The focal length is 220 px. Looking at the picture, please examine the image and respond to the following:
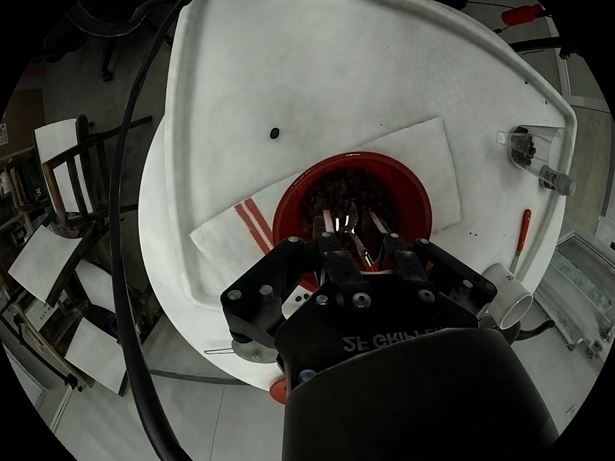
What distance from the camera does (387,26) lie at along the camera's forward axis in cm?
16.4

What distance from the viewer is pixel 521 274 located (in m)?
0.315

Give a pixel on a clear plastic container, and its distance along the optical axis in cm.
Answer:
(535,156), 14.9 cm

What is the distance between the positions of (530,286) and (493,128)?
45.5 cm

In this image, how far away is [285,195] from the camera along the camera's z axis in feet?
0.631

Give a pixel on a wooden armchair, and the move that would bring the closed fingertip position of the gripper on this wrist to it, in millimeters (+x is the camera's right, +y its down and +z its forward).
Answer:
(59,179), offset (-1156, -227, 371)

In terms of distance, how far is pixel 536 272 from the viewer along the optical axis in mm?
342

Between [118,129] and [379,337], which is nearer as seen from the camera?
[379,337]

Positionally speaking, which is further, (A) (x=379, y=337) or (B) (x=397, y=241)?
(B) (x=397, y=241)

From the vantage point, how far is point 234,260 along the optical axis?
275 mm

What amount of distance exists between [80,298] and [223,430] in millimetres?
1108

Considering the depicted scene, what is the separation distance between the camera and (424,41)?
0.169 metres

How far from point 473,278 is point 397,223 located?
157 millimetres

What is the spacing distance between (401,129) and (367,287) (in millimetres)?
209

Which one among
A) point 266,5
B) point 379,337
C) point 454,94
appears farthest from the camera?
point 454,94

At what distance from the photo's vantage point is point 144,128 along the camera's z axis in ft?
2.721

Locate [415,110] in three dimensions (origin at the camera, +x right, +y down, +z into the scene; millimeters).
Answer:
(123, -137, 210)

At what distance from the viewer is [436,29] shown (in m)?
0.158

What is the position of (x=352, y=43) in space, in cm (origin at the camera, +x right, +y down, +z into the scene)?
(4.8, -20.0, 17.8)
